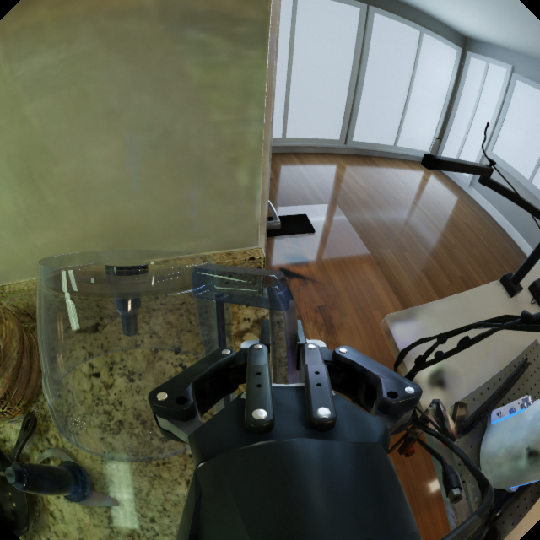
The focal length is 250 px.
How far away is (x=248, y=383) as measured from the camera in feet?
0.352

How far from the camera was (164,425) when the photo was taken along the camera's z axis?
0.318 feet

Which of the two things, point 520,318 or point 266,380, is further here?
point 266,380

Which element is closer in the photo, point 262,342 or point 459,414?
point 262,342

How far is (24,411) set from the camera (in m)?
0.232

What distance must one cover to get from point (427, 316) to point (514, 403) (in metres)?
0.287

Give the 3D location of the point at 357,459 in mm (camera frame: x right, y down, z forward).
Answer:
(23, 51, 52)

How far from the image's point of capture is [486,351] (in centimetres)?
39.9

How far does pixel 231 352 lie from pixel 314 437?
2.78 inches

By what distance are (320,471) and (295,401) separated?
2.32 inches

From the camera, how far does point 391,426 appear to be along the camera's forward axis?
0.089m

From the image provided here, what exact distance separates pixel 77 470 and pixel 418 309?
2.212 feet

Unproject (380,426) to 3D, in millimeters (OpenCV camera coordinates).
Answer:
(46, 65, 84)

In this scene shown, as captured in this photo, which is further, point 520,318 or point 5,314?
point 5,314

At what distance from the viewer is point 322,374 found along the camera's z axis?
113 mm

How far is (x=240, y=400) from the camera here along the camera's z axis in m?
0.106

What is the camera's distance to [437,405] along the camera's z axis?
0.276 metres
